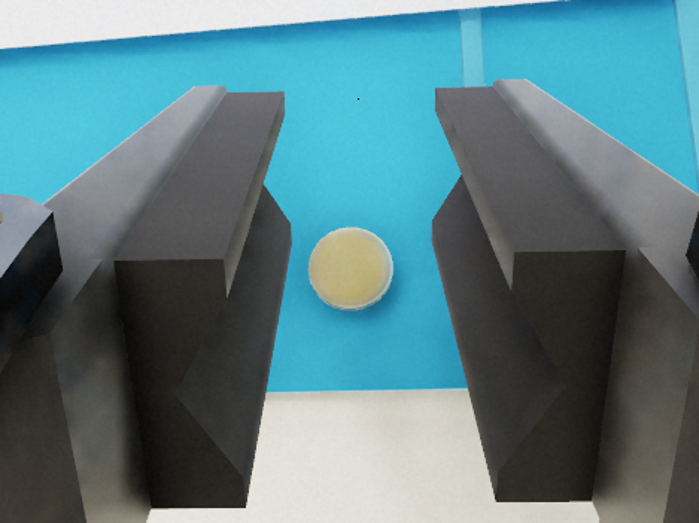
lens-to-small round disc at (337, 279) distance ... 5.2 in
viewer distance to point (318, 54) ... 5.7 in
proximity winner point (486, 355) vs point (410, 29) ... point (486, 355)
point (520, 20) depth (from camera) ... 5.8 in
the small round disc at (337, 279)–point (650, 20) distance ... 3.0 in
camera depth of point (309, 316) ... 5.3 in
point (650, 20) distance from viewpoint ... 5.7 in
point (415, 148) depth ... 5.5 in
